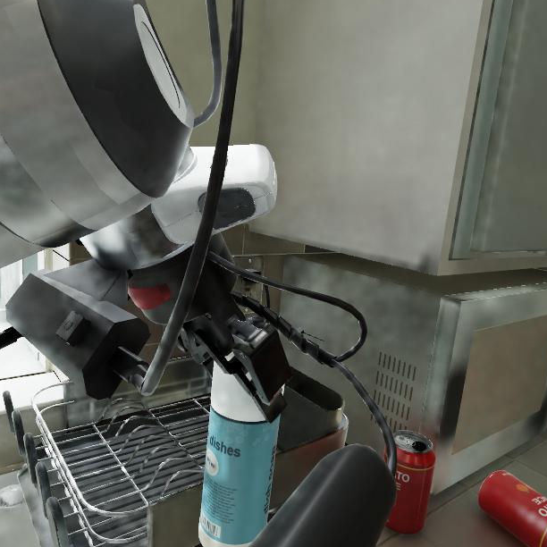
the spot at pixel (441,172) observed depth: 53.0 cm.
the dish rack at (178,533) range from camera: 47.5 cm.
closest between the spot at pixel (189,374) and the spot at pixel (432,227): The spot at pixel (432,227).
range the dish rack at (178,533) to the spot at pixel (441,172): 49.3 cm.
depth to the spot at pixel (258,271): 84.1 cm.
range the spot at pixel (214,437) to the spot at pixel (185,156): 23.6 cm.
